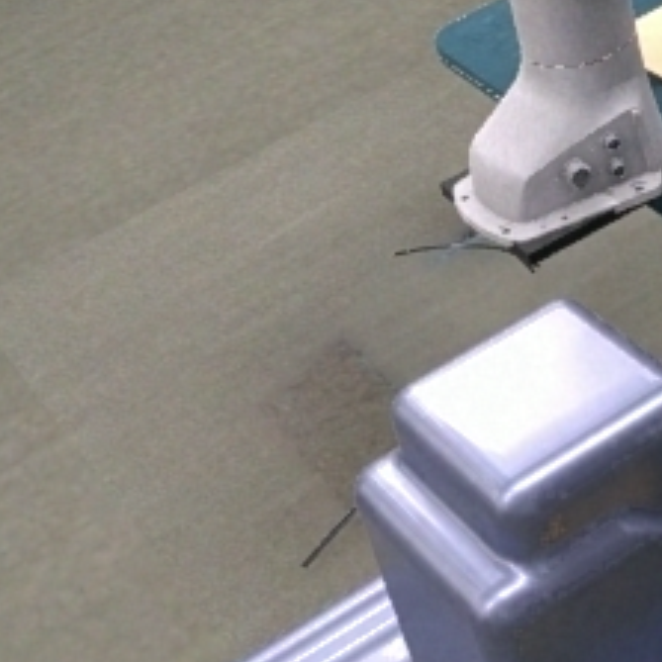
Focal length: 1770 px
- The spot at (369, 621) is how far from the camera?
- 1.85 m
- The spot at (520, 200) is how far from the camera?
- 1.66 m
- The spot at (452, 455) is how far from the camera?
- 1.46 m
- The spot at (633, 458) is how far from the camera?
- 1.43 m
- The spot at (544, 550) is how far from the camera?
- 1.42 m
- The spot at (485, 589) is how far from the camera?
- 1.43 m
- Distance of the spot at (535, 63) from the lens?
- 1.64 m
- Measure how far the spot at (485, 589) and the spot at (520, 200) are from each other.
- 0.41 m
